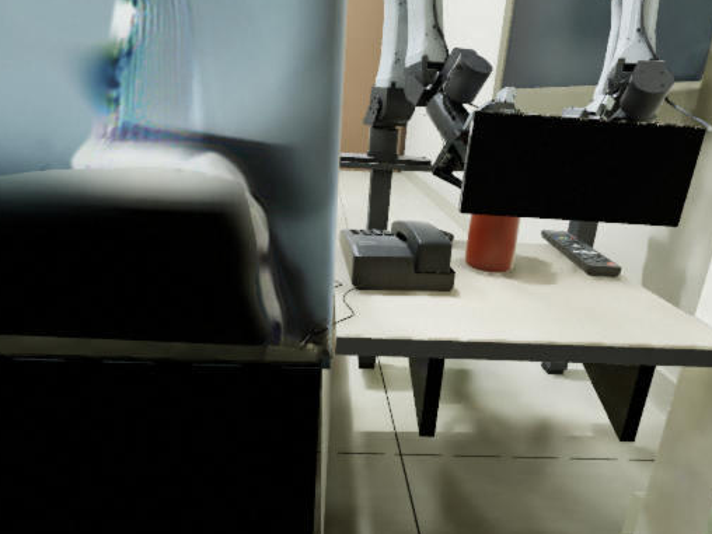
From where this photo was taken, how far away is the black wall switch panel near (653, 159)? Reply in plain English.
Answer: Roughly 46.7 centimetres from the viewpoint.
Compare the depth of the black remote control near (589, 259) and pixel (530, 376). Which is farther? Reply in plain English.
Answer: My answer is pixel (530, 376).
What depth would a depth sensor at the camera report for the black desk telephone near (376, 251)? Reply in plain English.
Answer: 62.8 centimetres from the camera.
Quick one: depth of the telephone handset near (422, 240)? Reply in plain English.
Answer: Somewhere near 62.6 centimetres.
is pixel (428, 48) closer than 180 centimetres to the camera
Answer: Yes.
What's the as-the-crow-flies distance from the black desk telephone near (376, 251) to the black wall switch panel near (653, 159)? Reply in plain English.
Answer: The distance is about 32.0 centimetres.
